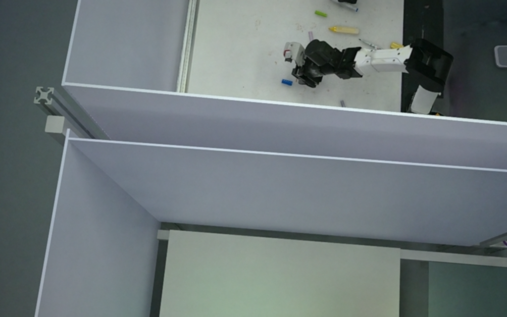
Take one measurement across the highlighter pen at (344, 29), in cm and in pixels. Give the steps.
Real span ~ 10.5 cm
Endpoints: (328, 28), (359, 31)
Span in pixels = sqrt((359 - 328)**2 + (31 - 28)**2) = 31 px
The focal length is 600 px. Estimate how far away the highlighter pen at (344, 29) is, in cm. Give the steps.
Depth = focal length * real span / span in pixels = 600 * 10.5 / 31 = 203.2 cm
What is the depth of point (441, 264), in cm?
183.2
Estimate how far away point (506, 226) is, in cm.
147.8
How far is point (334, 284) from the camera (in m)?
1.81
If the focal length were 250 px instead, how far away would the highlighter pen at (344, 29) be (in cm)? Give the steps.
Depth = focal length * real span / span in pixels = 250 * 10.5 / 31 = 84.7 cm
